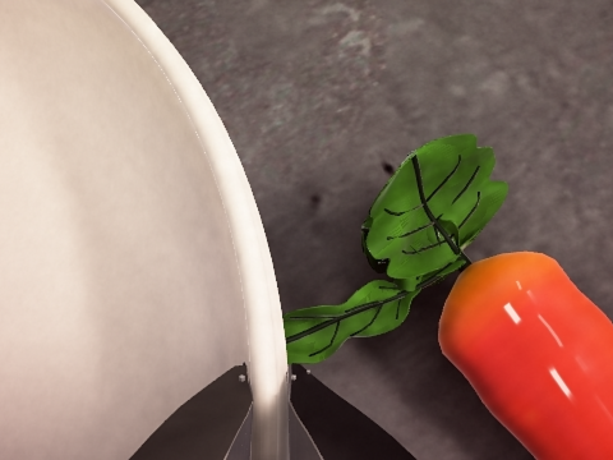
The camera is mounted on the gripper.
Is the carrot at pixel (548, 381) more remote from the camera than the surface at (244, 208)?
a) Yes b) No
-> a
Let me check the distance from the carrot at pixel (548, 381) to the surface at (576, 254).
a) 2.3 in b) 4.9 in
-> a
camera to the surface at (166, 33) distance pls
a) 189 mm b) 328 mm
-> b
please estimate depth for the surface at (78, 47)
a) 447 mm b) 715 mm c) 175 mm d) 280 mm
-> c
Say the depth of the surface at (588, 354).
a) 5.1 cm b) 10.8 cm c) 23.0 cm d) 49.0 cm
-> c
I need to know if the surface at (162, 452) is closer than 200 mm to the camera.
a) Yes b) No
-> a
